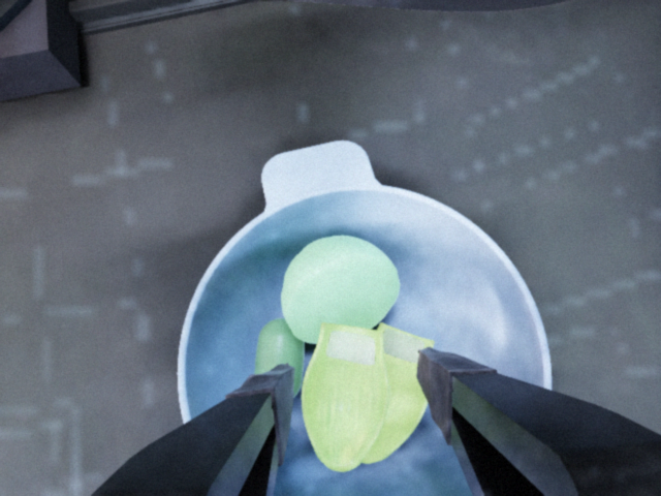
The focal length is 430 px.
Input: what is distance of point (652, 261) to the camera
Output: Approximately 201 mm.
Input: Which one's nearer, point (417, 335) or point (647, 83)?
Output: Point (417, 335).
Input: Can you see whether point (594, 442) or point (470, 274) is farther from the camera?
Output: Point (470, 274).
Input: How far is point (635, 215) from me, looking through this camera?
Output: Approximately 207 mm.
Input: Could you estimate how far point (370, 390) is from the camera?
Output: Approximately 169 mm.
Input: Say how far point (370, 390) is from point (470, 274).
Output: Approximately 60 mm.
